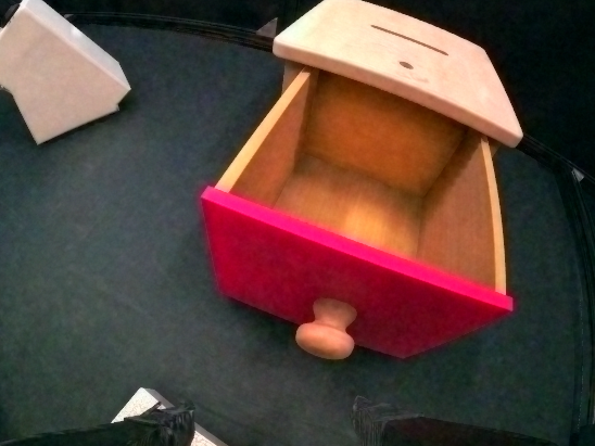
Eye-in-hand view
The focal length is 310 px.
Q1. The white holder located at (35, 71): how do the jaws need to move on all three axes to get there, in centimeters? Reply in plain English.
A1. 19.8 cm left, 18.7 cm up and 8.2 cm forward, relative to the hand.

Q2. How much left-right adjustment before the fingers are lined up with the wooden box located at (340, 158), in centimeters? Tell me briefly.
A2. From here, 4.9 cm right.

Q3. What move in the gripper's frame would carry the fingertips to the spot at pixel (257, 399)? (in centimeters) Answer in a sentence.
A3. The TCP reaches the spot at pixel (257, 399) after a tool-frame translation of 0.9 cm left, 2.7 cm down and 4.4 cm forward.

